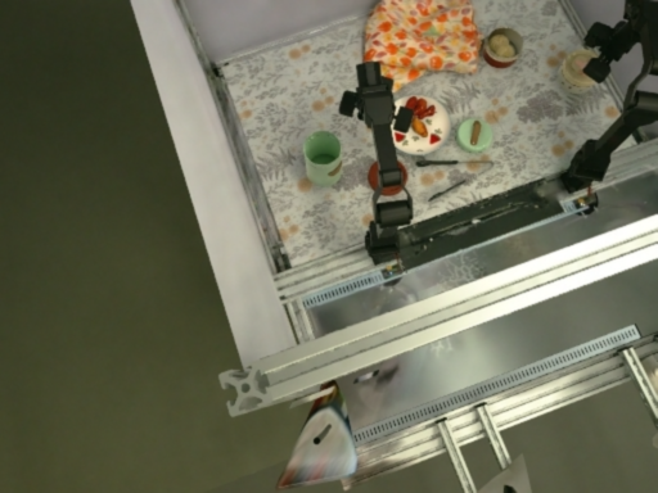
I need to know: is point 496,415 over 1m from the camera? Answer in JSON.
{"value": true}
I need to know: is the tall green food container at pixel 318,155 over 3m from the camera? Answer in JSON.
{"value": false}
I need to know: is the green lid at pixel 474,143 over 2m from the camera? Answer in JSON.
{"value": false}
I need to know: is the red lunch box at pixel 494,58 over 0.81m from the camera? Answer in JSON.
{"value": true}
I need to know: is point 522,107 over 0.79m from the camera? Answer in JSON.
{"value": true}
